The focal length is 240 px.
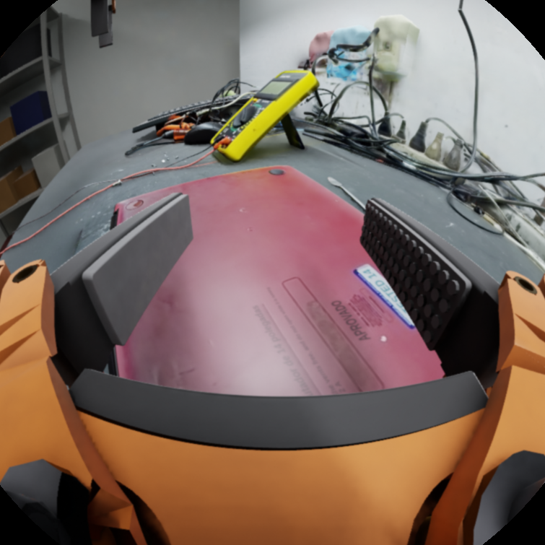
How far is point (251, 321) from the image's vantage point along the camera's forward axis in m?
0.12

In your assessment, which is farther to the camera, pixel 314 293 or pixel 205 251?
pixel 205 251

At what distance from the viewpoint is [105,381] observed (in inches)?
0.72

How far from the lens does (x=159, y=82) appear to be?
123.0cm

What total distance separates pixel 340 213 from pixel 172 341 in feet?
0.54

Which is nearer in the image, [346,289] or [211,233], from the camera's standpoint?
[346,289]

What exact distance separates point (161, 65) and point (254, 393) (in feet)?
6.74

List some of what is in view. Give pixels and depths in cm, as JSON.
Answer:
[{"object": "black keyboard", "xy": [168, 114], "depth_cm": 50.1}, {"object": "yellow multimeter", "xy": [260, 111], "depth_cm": 29.8}, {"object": "cable", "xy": [458, 175], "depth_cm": 27.8}]

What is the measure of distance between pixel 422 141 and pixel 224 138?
366 millimetres

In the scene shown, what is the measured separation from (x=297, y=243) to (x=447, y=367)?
0.430 feet

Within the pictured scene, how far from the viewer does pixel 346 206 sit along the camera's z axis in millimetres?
211

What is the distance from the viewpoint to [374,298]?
13.0 centimetres

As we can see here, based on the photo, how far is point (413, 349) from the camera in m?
0.11

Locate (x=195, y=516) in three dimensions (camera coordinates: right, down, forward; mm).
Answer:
(-5, 17, 9)

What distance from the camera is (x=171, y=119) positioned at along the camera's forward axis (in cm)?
47.8

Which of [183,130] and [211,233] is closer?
[211,233]

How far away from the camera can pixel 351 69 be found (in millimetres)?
421

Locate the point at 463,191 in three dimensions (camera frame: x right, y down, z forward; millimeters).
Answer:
(310, -131, 284)
